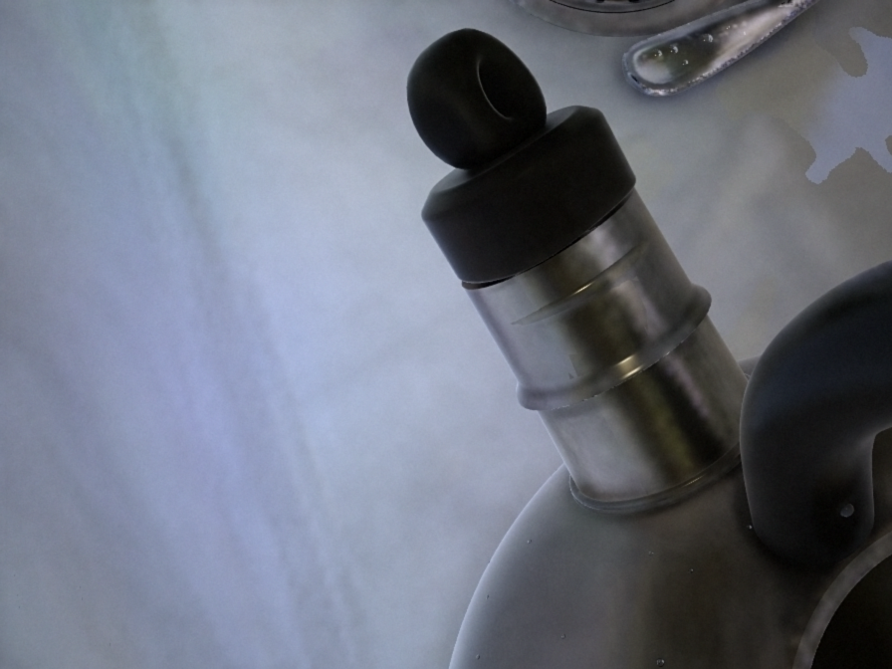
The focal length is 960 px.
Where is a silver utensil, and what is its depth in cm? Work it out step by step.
Location: (653, 68)
Edges: (626, 79), (802, 12)
Apparent size = sqrt((802 - 626)^2 + (79 - 12)^2) = 188 px
True size ≈ 7.0 cm
Distance = focal length * true size / apparent size = 960 * 7.0 / 188 = 35.7 cm
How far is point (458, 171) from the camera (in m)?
0.168
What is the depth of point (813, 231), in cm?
32.5
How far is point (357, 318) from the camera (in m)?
0.310
